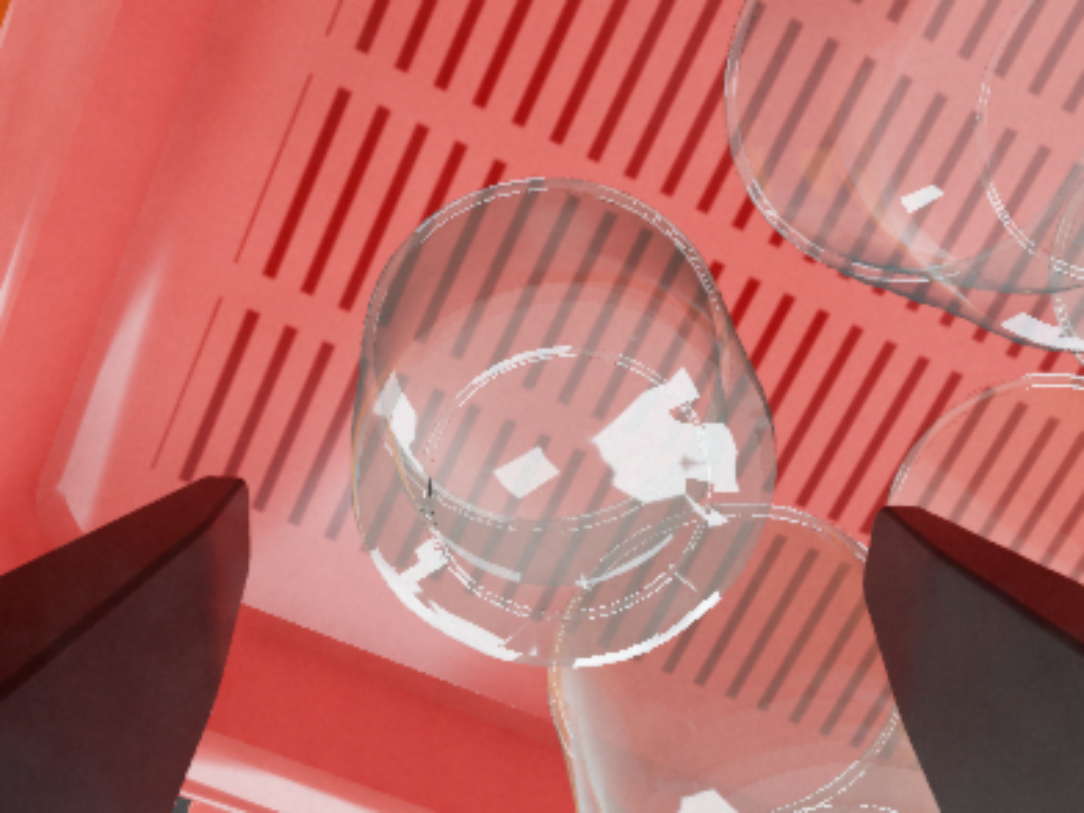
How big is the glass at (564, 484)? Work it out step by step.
Real span ≈ 6.2 cm
Edges: (564, 177), (564, 665)
Span in pixels = 665 - 177 = 488 px
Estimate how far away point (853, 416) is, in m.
0.163
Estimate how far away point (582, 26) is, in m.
0.146
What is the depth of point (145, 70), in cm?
13.6
